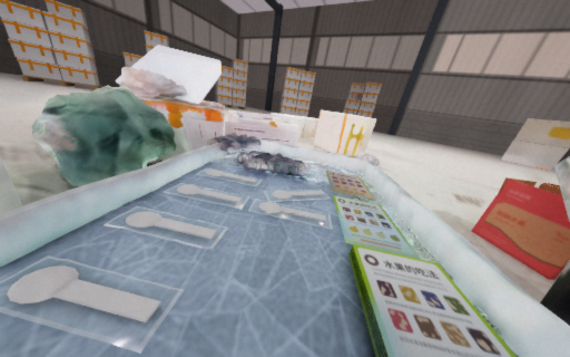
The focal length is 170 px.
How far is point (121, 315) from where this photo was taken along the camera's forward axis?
0.11m

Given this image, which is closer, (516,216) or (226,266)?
(226,266)

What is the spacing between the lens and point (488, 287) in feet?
0.52

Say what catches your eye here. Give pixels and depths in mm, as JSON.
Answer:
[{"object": "spoon packet", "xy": [64, 292], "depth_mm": 111}, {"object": "green sack", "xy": [100, 124], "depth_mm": 649}, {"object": "white foam spoon bin", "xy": [542, 331], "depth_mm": 122}]

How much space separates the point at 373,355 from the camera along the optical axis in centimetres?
11.2

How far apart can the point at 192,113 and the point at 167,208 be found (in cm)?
96.9

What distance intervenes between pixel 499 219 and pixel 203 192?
1172mm

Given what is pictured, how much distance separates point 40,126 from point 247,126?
811mm

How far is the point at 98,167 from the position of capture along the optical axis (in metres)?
0.60

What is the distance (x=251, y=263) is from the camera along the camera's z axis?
161 mm

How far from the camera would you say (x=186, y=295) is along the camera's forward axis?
12.7 cm

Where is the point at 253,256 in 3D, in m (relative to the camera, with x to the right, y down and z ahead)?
(-0.032, 0.077, 0.169)

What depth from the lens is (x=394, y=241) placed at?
221 millimetres

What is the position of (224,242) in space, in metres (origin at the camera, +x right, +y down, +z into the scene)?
(-0.064, 0.067, 0.179)

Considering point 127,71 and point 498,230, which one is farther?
point 127,71

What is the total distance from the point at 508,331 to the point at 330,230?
0.527 feet

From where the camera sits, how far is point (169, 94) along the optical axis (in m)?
0.98
